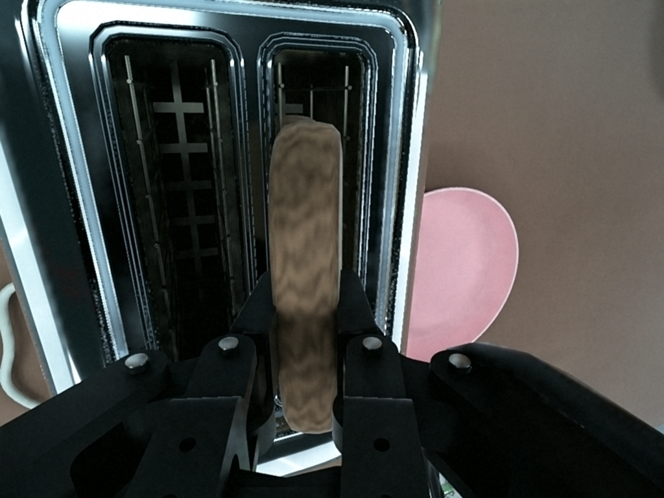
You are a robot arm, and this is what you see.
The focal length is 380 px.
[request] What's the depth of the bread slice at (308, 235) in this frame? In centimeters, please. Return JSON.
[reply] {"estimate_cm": 9.7}
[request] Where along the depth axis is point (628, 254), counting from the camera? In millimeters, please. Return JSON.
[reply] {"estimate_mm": 518}
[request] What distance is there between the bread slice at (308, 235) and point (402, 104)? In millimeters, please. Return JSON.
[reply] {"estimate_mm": 66}
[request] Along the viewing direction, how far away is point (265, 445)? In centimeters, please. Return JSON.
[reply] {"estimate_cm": 9.2}
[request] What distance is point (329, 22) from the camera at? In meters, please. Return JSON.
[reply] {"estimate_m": 0.119}
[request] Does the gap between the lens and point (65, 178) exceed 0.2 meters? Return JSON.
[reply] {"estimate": false}
